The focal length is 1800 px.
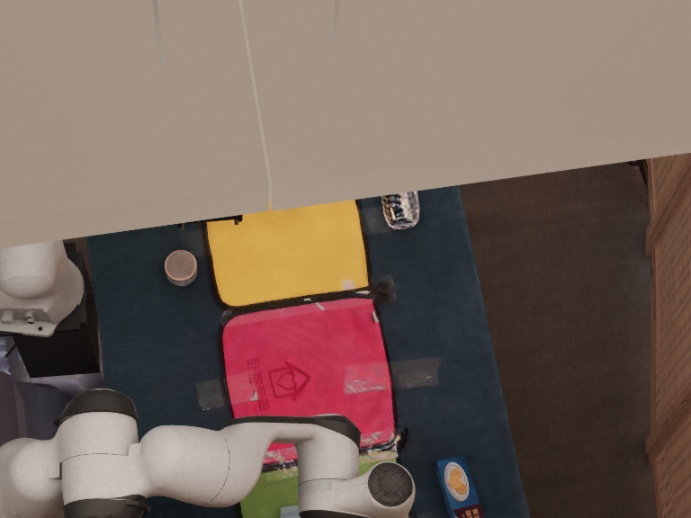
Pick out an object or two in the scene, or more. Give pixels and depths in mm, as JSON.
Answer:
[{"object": "pink cloth", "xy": [268, 353], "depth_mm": 3308}]

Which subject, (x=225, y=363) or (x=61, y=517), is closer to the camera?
(x=61, y=517)

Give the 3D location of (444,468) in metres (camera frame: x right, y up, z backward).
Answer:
(0.175, -0.372, -3.205)

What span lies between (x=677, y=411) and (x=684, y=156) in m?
0.546

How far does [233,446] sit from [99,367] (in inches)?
42.31

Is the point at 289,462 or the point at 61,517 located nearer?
the point at 61,517

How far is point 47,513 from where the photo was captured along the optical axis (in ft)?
8.614

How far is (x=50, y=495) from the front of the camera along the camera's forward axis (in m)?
2.583

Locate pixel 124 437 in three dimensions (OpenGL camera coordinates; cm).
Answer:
(-31.4, -25.4, -255.8)

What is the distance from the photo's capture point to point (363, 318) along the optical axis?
3339 mm

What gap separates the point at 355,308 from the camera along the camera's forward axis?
3.345 metres

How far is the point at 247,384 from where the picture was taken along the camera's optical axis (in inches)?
129.38

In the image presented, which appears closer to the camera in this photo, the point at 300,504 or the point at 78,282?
the point at 300,504

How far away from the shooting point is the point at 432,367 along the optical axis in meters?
3.316

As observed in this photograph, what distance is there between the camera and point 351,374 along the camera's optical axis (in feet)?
10.831

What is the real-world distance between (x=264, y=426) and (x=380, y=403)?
0.632 metres

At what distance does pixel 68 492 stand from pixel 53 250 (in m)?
0.574

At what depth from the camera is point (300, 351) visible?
3312 millimetres
